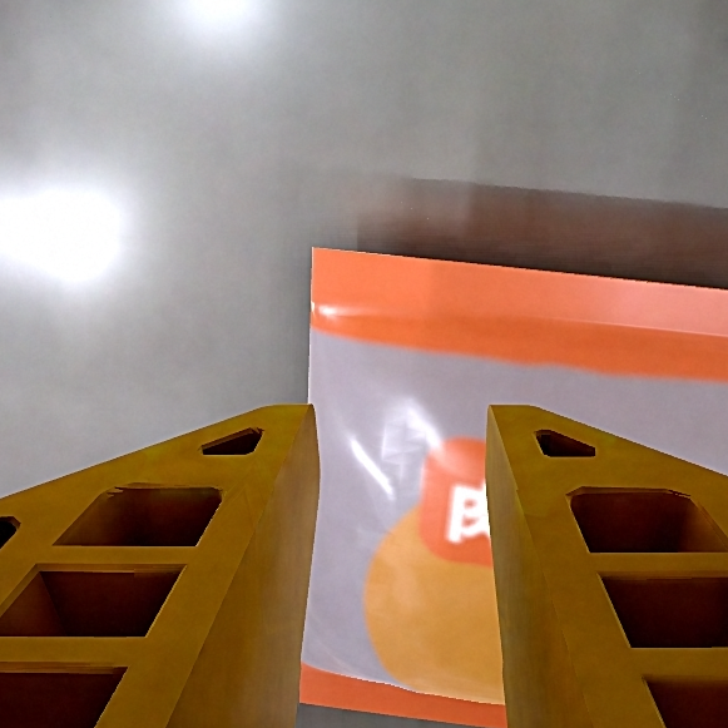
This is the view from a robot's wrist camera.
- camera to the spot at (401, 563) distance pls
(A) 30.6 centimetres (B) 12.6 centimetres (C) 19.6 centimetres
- (C) 19.6 centimetres
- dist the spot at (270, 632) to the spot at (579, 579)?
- 3.0 centimetres
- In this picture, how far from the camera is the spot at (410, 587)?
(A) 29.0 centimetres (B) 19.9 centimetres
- (B) 19.9 centimetres
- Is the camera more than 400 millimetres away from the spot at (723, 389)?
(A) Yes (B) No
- (B) No
